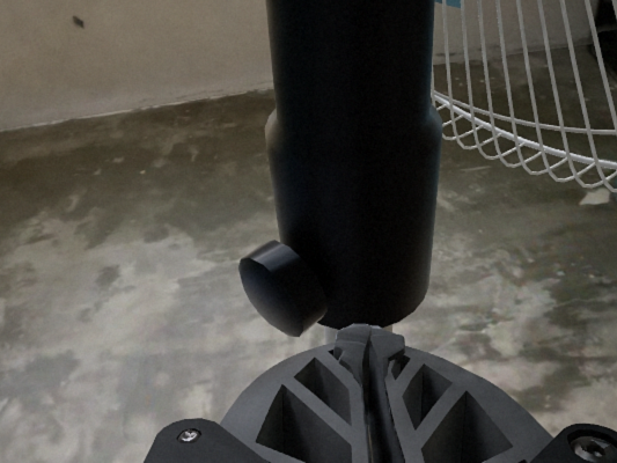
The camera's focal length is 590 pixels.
Please compute the straight-line distance between the spot at (299, 5) and the fan stand at (331, 196). Give it in centimetres. Tell me briefly.
It's about 4.9 centimeters.
What's the length of the vector from the spot at (365, 28) to the spot at (379, 258), in centimetres? Tell me briefly.
approx 6.8 centimeters
Which is farther from the spot the photo was taken from, the spot at (287, 284) or the spot at (299, 5)? Tell me briefly.
My answer is the spot at (287, 284).
Now determine: the spot at (391, 428) or the fan stand at (331, 196), which is farther from the camera? Tell me briefly.
That's the fan stand at (331, 196).
Find the distance between the spot at (310, 317) and the camera. Give it in centimetres. Tell me briefly.
That's 17.6 centimeters.
